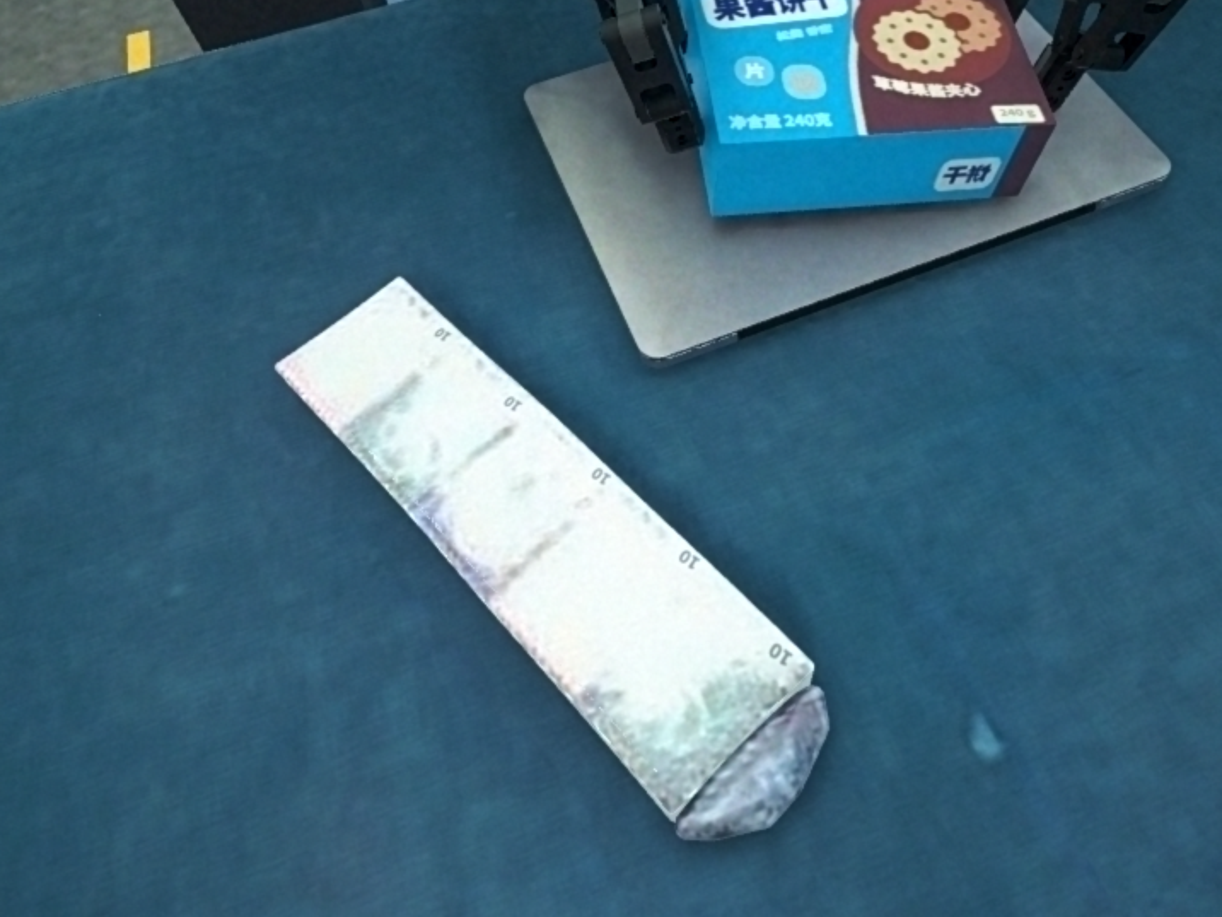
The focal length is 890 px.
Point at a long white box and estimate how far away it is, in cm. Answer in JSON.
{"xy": [722, 736], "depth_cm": 33.4}
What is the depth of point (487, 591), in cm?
36.7
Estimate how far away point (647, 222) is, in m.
0.474
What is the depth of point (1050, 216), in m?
0.465
